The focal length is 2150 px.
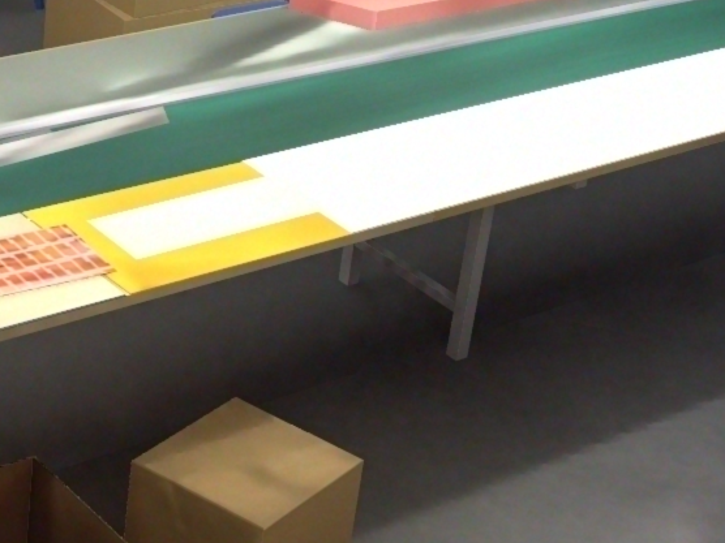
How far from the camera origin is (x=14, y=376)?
5.102 m

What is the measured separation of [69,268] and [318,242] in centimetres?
54.1

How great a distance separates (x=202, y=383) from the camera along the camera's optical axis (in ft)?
17.027

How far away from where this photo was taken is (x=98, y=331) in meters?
5.339

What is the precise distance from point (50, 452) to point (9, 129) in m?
0.737

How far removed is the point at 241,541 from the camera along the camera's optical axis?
163.98 inches

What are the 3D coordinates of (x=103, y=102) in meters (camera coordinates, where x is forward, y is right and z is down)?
(4.902, -0.590, -0.387)

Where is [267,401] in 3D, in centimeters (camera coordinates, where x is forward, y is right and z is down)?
(515.7, -22.7, 31.3)

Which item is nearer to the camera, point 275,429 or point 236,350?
point 275,429

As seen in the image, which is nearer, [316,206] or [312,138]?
[316,206]

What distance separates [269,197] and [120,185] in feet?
1.038

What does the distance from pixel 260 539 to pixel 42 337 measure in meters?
1.331

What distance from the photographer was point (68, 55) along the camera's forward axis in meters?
5.109

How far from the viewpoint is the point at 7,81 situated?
16.182 ft

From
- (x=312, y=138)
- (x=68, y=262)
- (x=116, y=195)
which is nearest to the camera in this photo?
(x=68, y=262)

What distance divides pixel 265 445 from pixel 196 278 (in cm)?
39.0

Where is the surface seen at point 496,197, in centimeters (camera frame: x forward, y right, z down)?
(475.8, 29.5, -16.4)

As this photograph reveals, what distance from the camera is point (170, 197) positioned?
452.5 centimetres

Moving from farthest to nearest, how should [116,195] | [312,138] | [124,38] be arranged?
[124,38]
[312,138]
[116,195]

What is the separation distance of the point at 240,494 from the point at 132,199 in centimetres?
69.2

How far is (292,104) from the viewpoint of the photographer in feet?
16.545

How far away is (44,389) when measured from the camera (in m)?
5.070

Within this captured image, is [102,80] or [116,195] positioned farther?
[102,80]
